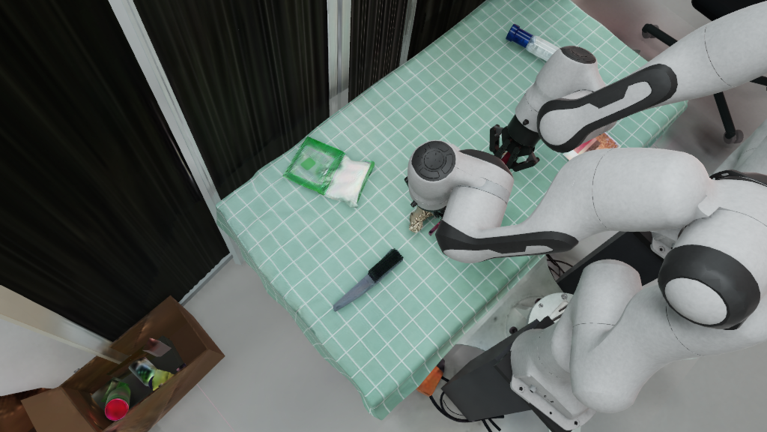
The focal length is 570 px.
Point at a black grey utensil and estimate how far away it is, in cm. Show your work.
Position in the image: (363, 288)
Edge pixels: (336, 311), (399, 252)
Size in the image = √((399 - 336)² + (311 - 252)²) = 86 px
Real size ≈ 19.8 cm
Distance from the camera = focal length × real size / size in the image = 570 × 19.8 / 86 = 131.2 cm
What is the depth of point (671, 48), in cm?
92.5
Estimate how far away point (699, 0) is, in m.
2.086
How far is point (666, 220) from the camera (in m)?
0.679
